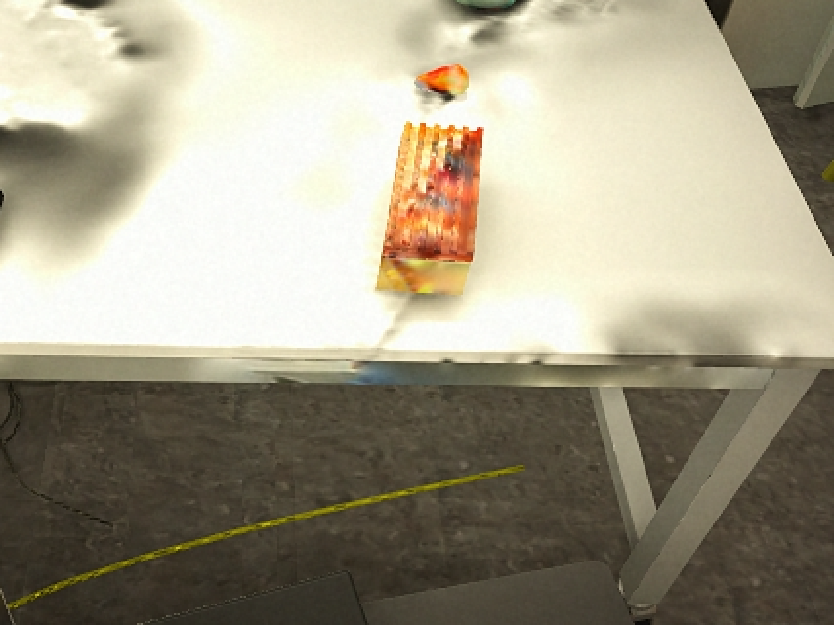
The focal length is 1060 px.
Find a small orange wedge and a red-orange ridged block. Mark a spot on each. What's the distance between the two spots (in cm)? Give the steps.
Small orange wedge: pixel (458, 79), depth ≈ 145.3 cm
Red-orange ridged block: pixel (442, 166), depth ≈ 126.6 cm
Gap across the image ≈ 14.1 cm
Depth gap = 145.3 − 126.6 = 18.7 cm
Straight-line distance = √(gap across the image² + depth gap²) = √(14.1² + 18.7²) = 23.4 cm
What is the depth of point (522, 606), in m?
1.007
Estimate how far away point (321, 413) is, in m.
2.033
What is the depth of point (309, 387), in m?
2.072
